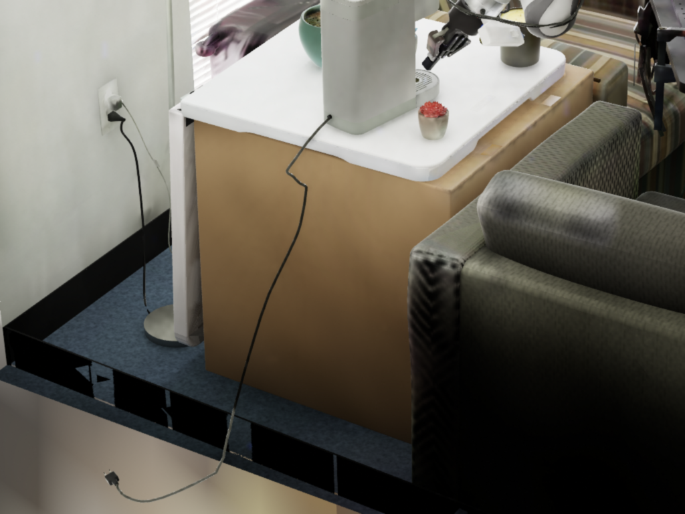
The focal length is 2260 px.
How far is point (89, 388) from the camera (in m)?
4.93
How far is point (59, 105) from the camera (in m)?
4.97
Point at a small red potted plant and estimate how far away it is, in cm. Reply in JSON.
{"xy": [435, 118], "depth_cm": 444.8}
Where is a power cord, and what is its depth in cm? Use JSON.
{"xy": [109, 478], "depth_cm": 490.4}
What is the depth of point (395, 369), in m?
4.67
